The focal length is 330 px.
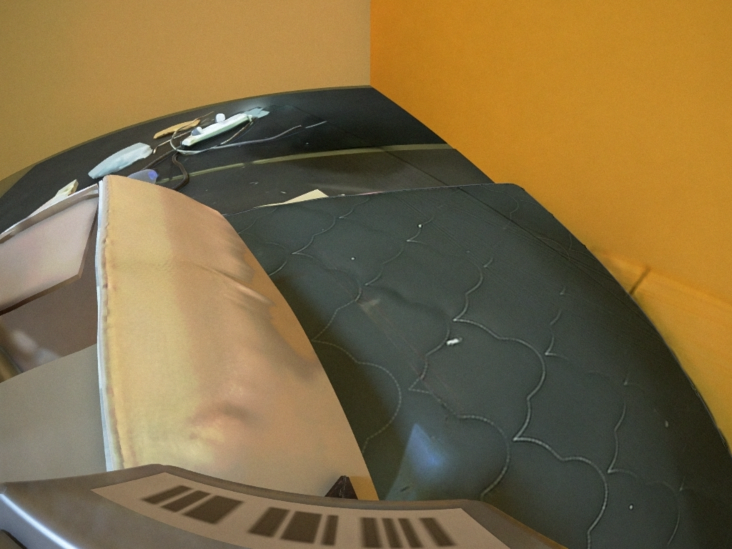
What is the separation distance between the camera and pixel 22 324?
0.748 ft

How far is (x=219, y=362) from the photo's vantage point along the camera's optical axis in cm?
14.1

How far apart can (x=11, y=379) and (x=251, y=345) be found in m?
0.15

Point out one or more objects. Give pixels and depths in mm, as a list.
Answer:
- pale blue cloth (134, 151): 943 mm
- white power strip (197, 139): 933 mm

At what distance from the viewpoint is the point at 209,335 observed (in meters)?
0.15

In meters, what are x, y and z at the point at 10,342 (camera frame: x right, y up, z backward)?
(-0.426, -0.081, -0.220)

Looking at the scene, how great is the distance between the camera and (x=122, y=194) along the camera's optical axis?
8.05 inches

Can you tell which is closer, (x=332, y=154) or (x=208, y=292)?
(x=208, y=292)

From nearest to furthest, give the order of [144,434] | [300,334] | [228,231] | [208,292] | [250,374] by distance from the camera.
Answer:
[144,434] < [250,374] < [208,292] < [300,334] < [228,231]

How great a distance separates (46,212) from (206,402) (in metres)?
0.26

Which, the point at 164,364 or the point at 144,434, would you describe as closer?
the point at 144,434

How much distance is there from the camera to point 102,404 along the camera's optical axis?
96 mm

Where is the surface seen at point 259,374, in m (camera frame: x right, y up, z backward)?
(-0.053, -0.049, -0.151)

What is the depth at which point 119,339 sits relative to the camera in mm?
113

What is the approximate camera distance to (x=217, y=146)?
3.002ft

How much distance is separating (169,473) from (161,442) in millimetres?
99

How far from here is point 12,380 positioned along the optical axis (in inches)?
3.77

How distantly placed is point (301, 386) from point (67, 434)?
12.6 cm
